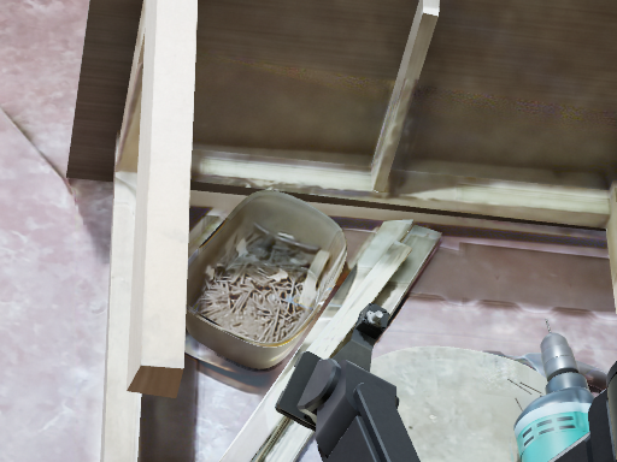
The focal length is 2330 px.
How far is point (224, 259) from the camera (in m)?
2.684
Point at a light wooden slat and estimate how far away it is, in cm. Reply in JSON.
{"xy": [363, 297], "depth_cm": 266.6}
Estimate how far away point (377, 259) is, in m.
2.719
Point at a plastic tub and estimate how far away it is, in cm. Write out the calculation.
Position in the image: (246, 224)
Edge pixels: (205, 239), (316, 315)
Span in the image = sqrt((316 - 205)^2 + (315 - 239)^2) = 135 px
True span ≈ 15.8 cm
Depth = focal length * true span / span in the image = 2330 * 15.8 / 135 = 272.7 cm
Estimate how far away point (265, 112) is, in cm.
267.7
